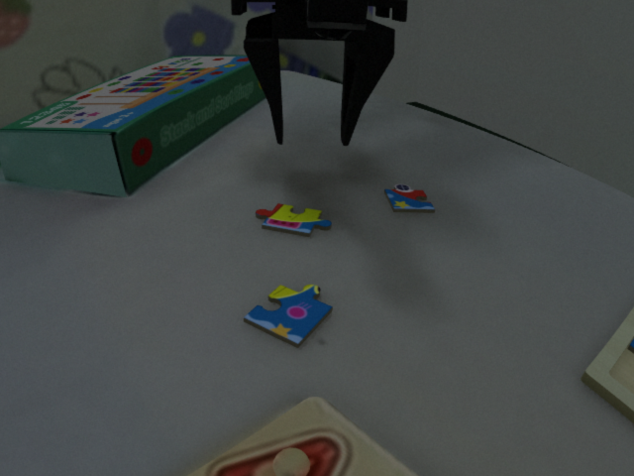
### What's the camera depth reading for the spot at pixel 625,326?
It's 18.7 centimeters away.

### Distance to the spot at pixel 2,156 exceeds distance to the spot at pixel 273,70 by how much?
Approximately 4.9 centimeters.

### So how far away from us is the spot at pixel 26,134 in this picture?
Its depth is about 27.7 centimeters.

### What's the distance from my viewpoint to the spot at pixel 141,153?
Depth: 29.4 centimeters.

